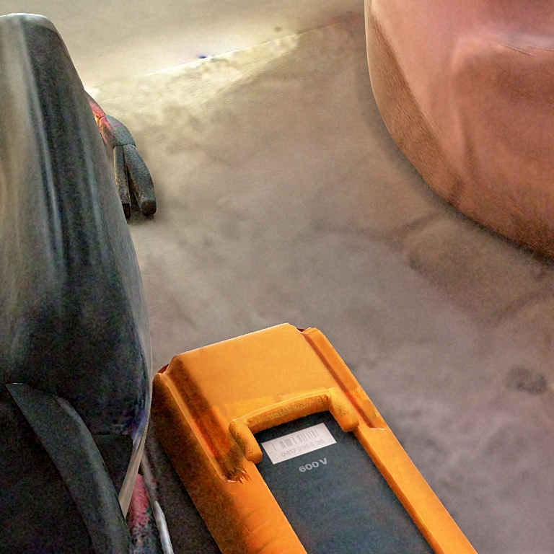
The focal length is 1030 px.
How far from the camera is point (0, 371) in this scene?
0.34 m

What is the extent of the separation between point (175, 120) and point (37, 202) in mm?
296

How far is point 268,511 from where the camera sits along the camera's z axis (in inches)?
15.75

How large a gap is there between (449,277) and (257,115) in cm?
18.0

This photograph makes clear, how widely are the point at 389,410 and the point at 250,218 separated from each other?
0.504ft

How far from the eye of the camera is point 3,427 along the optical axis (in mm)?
336

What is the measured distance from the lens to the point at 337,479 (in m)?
0.42

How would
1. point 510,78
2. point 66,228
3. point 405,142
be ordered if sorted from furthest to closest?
point 405,142 → point 510,78 → point 66,228

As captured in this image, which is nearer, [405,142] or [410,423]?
[410,423]

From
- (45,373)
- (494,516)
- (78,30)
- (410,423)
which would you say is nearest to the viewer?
(45,373)

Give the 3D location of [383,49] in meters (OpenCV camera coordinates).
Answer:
(0.065, -0.139, 0.628)

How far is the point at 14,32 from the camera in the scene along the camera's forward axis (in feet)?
1.52

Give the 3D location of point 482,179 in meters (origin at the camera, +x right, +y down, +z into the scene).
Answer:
(0.115, -0.054, 0.578)

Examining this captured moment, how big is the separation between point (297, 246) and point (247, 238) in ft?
0.09

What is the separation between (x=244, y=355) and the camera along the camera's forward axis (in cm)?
46.7

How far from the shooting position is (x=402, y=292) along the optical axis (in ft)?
1.83

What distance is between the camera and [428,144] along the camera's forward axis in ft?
1.97

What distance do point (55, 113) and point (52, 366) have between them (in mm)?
125

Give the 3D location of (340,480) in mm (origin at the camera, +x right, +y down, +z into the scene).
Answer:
(26, 83, 419)

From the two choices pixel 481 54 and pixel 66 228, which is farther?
pixel 481 54

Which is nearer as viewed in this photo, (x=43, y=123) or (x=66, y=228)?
(x=66, y=228)

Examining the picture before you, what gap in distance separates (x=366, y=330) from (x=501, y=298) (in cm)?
8.1

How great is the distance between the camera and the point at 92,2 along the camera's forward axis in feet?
2.48
